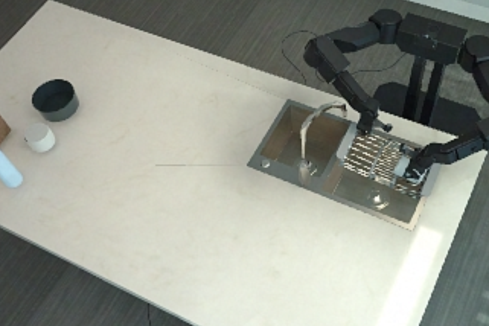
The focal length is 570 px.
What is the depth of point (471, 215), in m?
3.121
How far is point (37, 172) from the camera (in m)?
2.533
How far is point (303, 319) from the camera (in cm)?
209.6
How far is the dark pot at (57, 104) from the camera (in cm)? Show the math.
Actual size ≈ 19.5 cm
Opposite edges: (36, 110), (74, 91)
Apparent size = √((74 − 36)² + (110 − 91)²) = 42 px
Depth = focal length × actual size / apparent size = 570 × 19.5 / 42 = 264.6 cm
